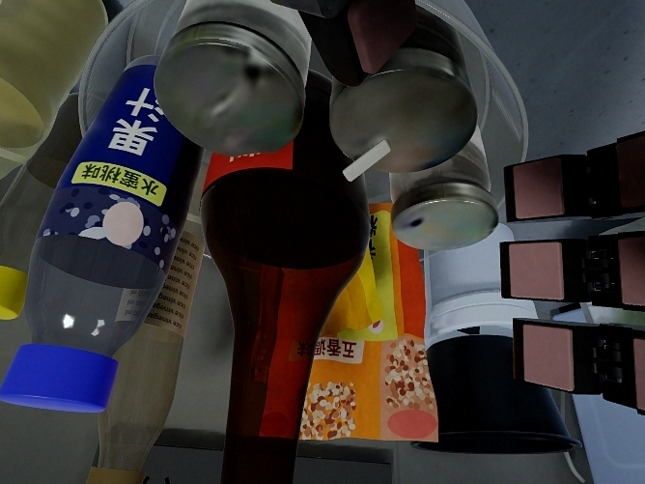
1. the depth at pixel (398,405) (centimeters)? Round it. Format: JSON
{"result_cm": 28}
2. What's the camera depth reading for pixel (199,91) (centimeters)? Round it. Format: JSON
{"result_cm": 17}
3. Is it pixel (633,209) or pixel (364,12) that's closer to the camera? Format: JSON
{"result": "pixel (364,12)"}
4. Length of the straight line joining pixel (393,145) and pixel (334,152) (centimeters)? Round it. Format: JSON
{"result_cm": 4}
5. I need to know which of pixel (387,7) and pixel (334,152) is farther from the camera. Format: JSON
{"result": "pixel (334,152)"}
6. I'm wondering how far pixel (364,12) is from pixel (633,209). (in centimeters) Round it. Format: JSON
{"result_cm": 12}
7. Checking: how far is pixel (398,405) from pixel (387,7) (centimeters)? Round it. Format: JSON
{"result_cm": 26}
